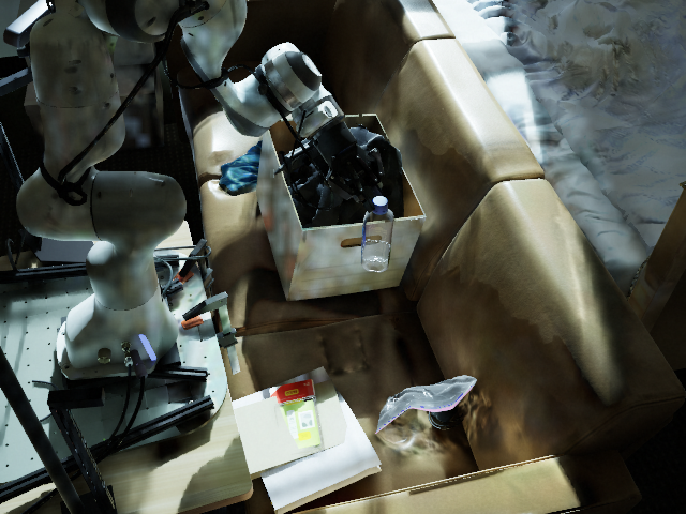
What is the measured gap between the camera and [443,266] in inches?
67.30

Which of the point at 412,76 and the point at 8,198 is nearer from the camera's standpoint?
the point at 412,76

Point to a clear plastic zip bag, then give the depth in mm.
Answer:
(455, 391), 1540 mm

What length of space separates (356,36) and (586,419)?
141.2 centimetres

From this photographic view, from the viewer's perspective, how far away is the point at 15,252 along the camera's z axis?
8.527ft

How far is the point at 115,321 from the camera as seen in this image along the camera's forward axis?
1274 mm

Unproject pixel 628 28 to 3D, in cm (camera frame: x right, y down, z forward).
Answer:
(84.5, -67.7, 217.4)

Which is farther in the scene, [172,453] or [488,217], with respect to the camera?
[488,217]

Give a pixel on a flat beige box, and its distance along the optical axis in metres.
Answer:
(266, 441), 1.534 metres

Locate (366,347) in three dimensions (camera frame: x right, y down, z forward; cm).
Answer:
(5.6, 22.0, 178.7)

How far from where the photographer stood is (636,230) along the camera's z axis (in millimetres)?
1660

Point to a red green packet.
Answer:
[304, 406]

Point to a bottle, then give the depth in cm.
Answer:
(381, 258), 149.6 cm

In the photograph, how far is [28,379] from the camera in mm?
1360

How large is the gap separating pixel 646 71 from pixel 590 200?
22.38 inches

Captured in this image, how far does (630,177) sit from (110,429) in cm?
129.5

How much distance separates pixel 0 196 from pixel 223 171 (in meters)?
1.128

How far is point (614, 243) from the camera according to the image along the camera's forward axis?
5.373ft

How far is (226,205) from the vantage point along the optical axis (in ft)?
6.795

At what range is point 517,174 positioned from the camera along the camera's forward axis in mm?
1639

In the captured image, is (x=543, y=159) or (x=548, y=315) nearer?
(x=548, y=315)

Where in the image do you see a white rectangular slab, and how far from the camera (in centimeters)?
(284,492), 145.9 centimeters
